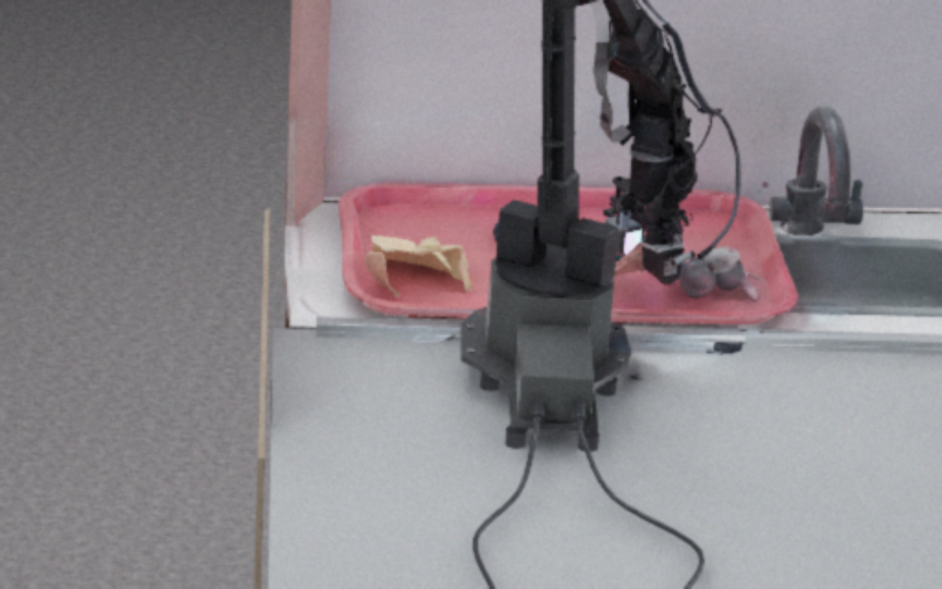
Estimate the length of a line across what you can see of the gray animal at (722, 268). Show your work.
Actual size ≈ 3.9 cm
Edges: (721, 288), (724, 246)
Size in pixels = sqrt((724 - 721)^2 + (288 - 246)^2) = 42 px
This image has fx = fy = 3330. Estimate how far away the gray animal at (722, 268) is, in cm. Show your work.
Depth = focal length * actual size / size in pixels = 3330 * 3.9 / 42 = 309.2 cm
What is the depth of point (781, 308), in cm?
298.7
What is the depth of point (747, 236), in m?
3.178
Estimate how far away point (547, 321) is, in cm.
280.9
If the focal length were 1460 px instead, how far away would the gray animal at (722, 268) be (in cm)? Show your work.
Depth = focal length * actual size / size in pixels = 1460 * 3.9 / 42 = 135.6 cm
